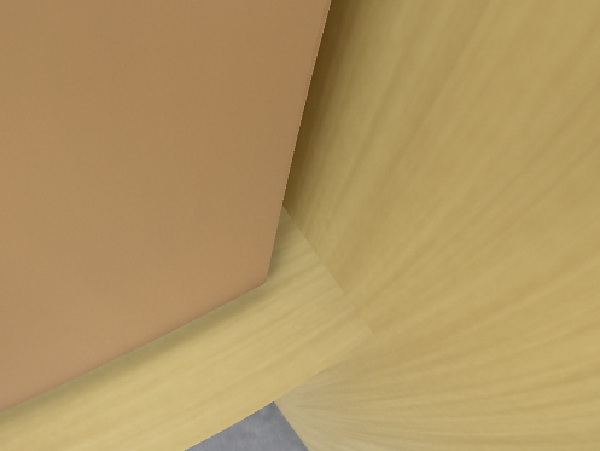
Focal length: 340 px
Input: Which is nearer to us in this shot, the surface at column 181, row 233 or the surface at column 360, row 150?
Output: the surface at column 181, row 233
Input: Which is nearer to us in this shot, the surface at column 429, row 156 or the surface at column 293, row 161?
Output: the surface at column 429, row 156
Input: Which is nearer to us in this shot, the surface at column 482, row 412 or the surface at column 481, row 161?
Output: the surface at column 481, row 161
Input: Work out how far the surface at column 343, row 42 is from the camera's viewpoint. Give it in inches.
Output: about 3.0 in
